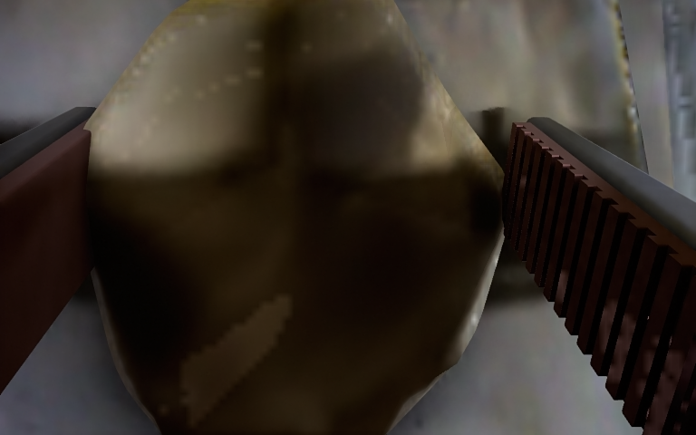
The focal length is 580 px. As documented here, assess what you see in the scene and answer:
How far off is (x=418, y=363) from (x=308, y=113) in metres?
0.05

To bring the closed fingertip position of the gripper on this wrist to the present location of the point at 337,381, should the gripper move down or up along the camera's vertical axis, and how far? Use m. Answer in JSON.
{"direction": "down", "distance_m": 0.039}

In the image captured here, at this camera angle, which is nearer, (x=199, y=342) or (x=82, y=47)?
(x=199, y=342)

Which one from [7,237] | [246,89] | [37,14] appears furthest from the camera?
[37,14]

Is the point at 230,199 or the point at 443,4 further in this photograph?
the point at 443,4

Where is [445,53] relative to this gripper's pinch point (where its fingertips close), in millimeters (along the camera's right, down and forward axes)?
(26, -23, 12)

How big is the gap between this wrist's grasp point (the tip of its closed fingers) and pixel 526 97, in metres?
0.05

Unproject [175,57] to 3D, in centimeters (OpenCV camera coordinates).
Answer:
(-2.5, -2.4, 8.5)

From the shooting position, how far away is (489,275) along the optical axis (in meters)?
0.11

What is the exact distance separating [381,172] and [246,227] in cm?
2.4

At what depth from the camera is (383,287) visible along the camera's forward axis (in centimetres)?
9.7

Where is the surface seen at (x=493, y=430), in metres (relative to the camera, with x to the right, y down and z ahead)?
(0.031, 0.046, 0.125)

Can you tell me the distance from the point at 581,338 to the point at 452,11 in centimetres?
7.6

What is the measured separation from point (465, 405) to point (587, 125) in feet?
0.21

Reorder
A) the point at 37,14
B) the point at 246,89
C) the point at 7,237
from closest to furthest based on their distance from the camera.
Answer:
the point at 7,237 < the point at 246,89 < the point at 37,14

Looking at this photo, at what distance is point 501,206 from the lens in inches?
4.09

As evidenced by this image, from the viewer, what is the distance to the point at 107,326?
9.0 cm

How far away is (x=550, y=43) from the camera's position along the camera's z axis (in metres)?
0.12

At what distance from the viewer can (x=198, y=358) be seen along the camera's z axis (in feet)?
0.30

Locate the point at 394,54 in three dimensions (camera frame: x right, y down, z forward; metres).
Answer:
(0.008, -0.026, 0.094)

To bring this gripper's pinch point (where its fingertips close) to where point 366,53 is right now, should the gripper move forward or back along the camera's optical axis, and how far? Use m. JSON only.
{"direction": "back", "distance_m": 0.017}

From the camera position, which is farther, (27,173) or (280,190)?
(280,190)

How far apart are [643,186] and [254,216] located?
0.05 m

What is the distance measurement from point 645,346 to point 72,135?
0.08 metres

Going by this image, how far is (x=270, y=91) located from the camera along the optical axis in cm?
8.9

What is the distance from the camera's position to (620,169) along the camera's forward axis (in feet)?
0.24

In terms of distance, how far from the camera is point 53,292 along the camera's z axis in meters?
0.07
